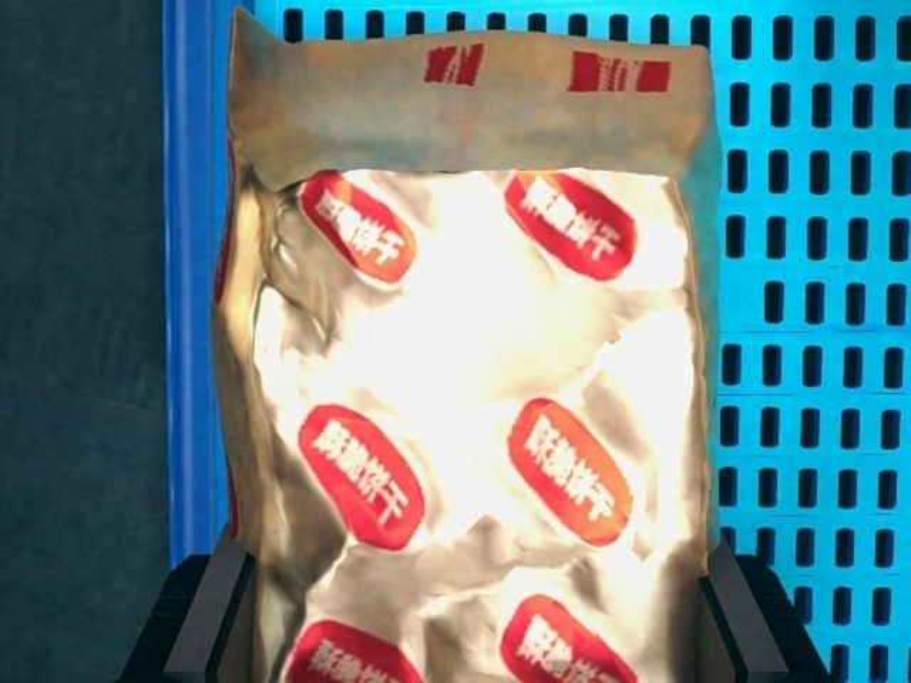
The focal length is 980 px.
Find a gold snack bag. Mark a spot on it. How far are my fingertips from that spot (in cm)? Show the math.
Where the fingertips would meet: pixel (471, 573), depth ≈ 15.7 cm
Gold snack bag: pixel (389, 269), depth ≈ 13.3 cm
Forward = object depth − fingertip depth = 13.3 − 15.7 = -2.4 cm
Right of the fingertips ≈ -1.2 cm
Down from the fingertips ≈ -4.7 cm
Total distance = √(forward² + right² + down²) = √((-2.4)² + (-1.2)² + (-4.7)²) = 5.4 cm
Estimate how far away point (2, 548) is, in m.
0.292
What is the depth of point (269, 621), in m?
0.140
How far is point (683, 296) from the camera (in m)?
0.133
